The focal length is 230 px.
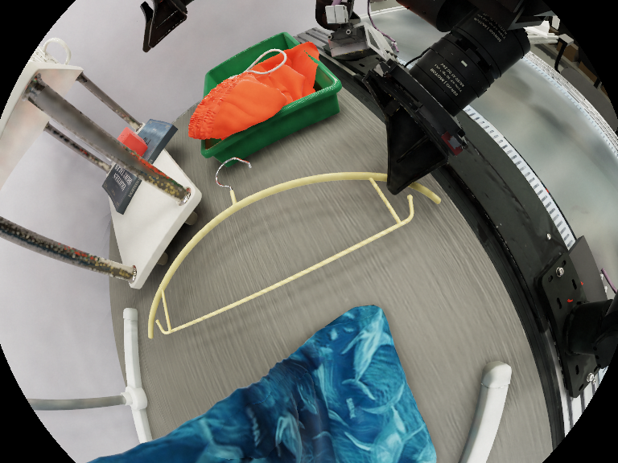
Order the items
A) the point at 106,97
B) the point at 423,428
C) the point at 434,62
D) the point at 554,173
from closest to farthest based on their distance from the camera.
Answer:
the point at 434,62, the point at 423,428, the point at 554,173, the point at 106,97

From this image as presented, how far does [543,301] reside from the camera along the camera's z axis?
0.161 meters

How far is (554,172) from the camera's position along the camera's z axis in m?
0.194

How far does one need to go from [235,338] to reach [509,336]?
350 mm

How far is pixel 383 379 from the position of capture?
18.7cm

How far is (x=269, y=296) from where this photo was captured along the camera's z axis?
27.8 centimetres

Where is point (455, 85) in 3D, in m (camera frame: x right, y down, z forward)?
(0.112, -0.111, 0.121)

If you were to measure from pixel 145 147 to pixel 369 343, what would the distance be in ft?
1.698

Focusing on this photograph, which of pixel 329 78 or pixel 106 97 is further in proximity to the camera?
pixel 106 97

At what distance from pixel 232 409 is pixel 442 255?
0.249 meters

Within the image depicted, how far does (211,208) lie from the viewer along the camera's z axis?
359mm

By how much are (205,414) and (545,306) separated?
34.1cm

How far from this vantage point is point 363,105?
33.6cm

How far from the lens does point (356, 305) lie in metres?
0.243

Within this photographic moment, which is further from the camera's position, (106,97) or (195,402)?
(106,97)

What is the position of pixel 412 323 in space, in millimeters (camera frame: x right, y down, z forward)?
(114, 101, 217)

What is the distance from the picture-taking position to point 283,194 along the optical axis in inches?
12.67

